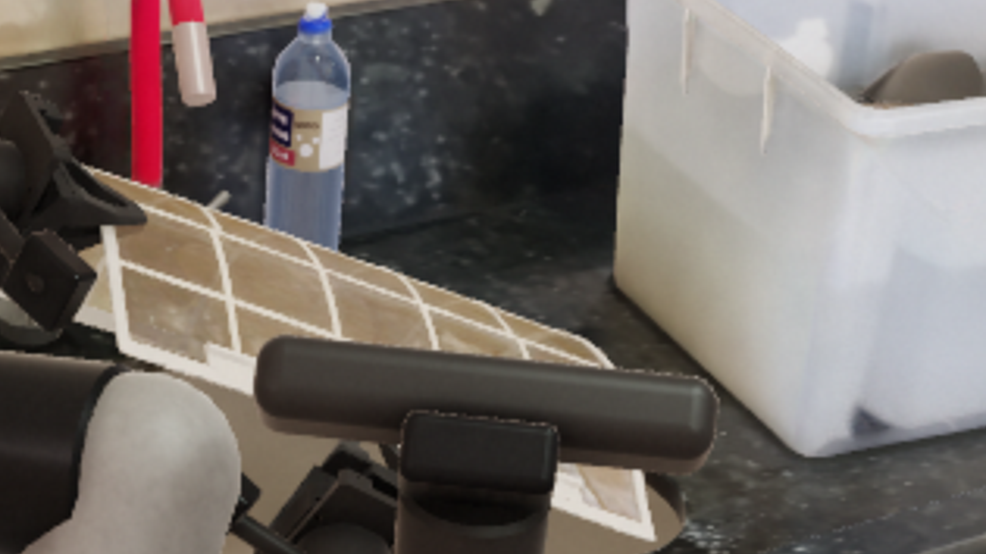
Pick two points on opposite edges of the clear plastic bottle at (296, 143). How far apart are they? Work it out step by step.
True size ~ 5.7 cm
Edge pixels: (269, 142), (343, 147)
Size in the image = sqrt((343 - 269)**2 + (147 - 142)**2) = 74 px
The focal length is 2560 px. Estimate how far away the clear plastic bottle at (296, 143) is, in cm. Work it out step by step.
Depth = focal length * true size / size in the image = 2560 * 5.7 / 74 = 197.2 cm
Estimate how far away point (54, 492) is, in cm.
102.9
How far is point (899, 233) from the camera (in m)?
1.754
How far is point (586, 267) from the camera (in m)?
2.086
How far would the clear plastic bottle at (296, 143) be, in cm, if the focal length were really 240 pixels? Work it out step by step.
Depth = focal length * true size / size in the image = 240 * 5.7 / 74 = 18.5 cm
